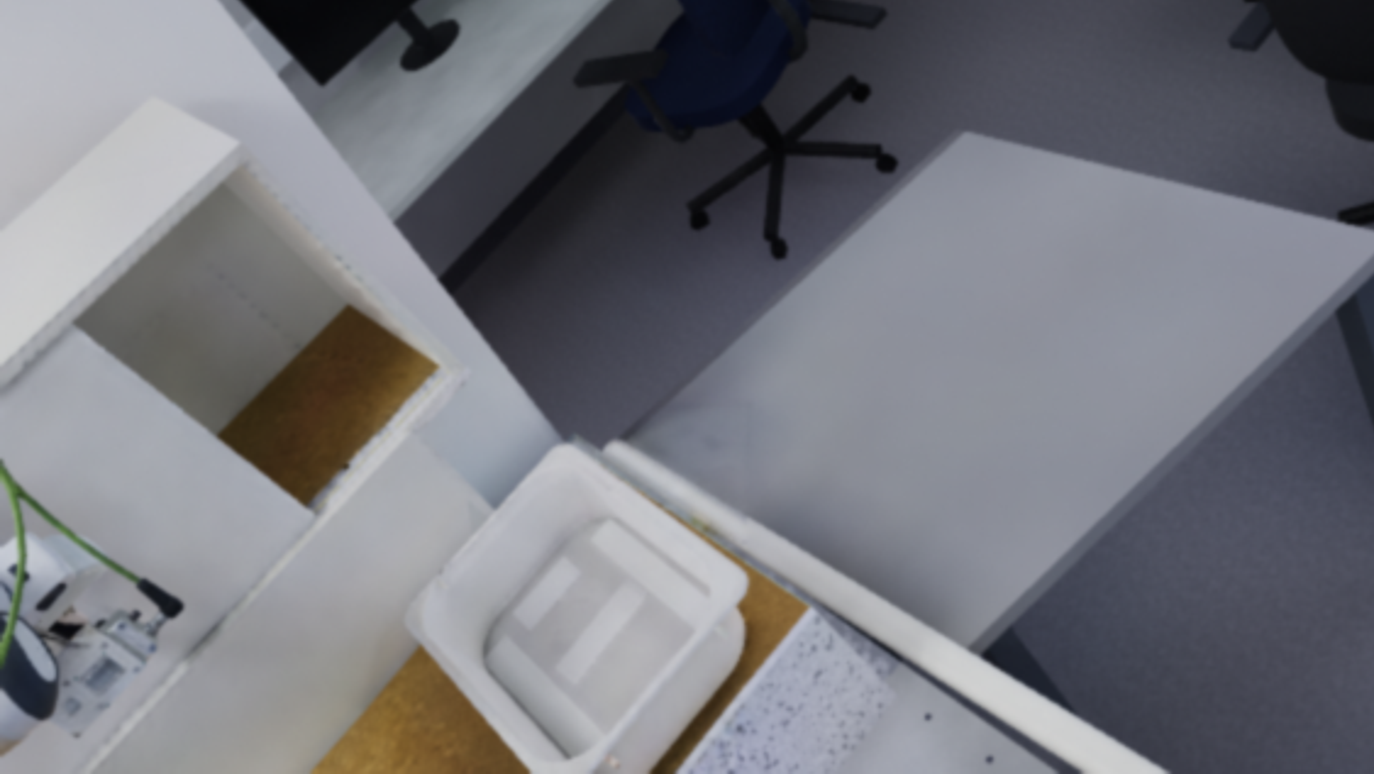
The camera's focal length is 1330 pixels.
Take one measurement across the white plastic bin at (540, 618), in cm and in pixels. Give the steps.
Actual span ≈ 29.4 cm
Edges: (493, 729), (678, 522)
Span in pixels = sqrt((678 - 493)^2 + (729 - 522)^2) = 278 px
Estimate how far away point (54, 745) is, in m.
1.479
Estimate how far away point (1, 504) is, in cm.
137.6
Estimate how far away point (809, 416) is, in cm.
193.7
